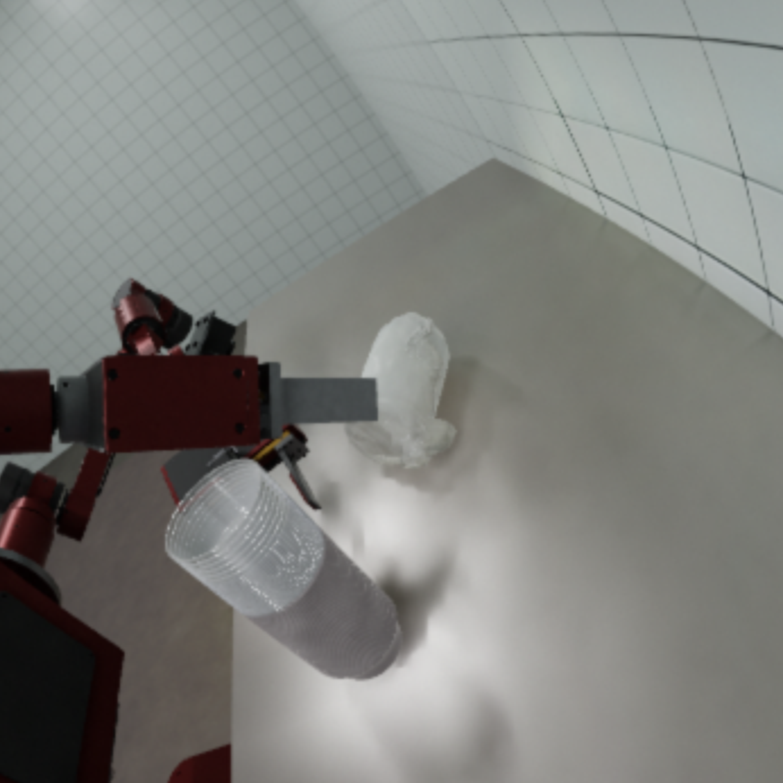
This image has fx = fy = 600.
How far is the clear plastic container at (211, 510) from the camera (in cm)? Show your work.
True size ≈ 10.7 cm
Edge pixels: (171, 556), (260, 467)
Size in pixels = sqrt((260 - 171)^2 + (556 - 467)^2) = 126 px
Depth = focal length * true size / size in pixels = 600 * 10.7 / 126 = 51.0 cm
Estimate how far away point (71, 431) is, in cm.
30.3
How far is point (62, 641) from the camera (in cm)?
70.6
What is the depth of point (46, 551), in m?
0.845
